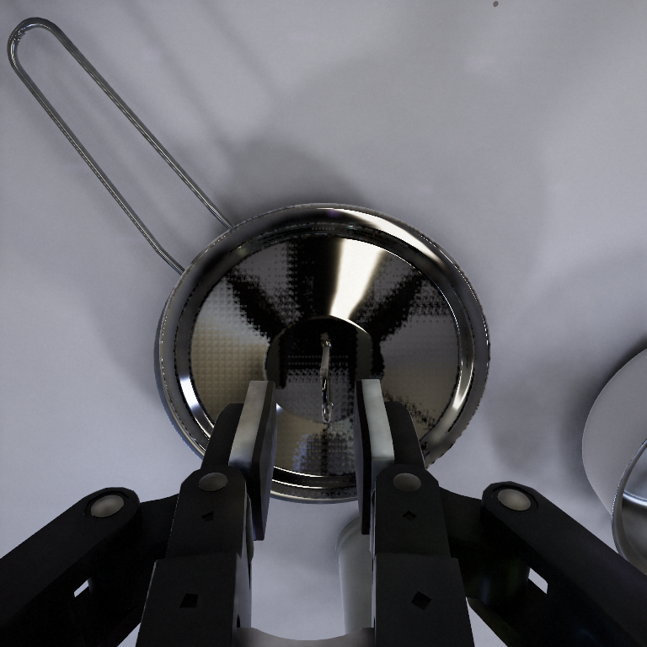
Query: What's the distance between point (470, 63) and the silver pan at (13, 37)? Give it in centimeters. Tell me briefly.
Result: Going straight from point (470, 63) to the silver pan at (13, 37) covers 11.9 cm.
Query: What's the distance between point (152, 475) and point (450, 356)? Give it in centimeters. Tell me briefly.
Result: Going straight from point (152, 475) to point (450, 356) covers 12.9 cm.
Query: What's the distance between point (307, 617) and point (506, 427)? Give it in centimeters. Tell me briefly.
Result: Going straight from point (307, 617) to point (506, 427) covers 13.0 cm.
